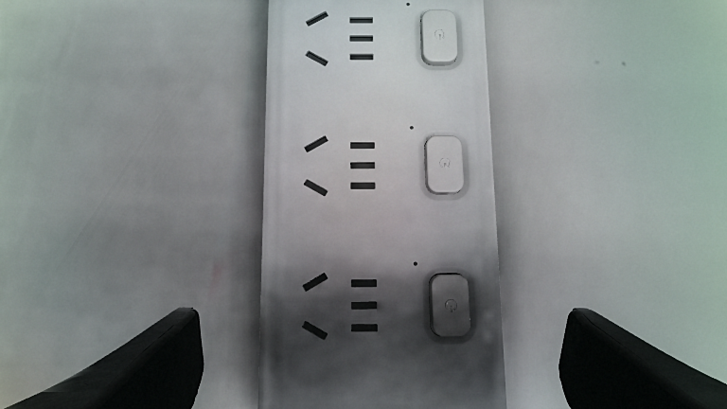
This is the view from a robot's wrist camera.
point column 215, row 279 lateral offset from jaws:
6cm to the left
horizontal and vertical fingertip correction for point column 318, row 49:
2cm to the left, then 7cm up
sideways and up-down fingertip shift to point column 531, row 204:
6cm to the right, then 2cm up
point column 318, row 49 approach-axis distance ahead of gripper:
5cm
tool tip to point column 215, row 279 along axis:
4cm
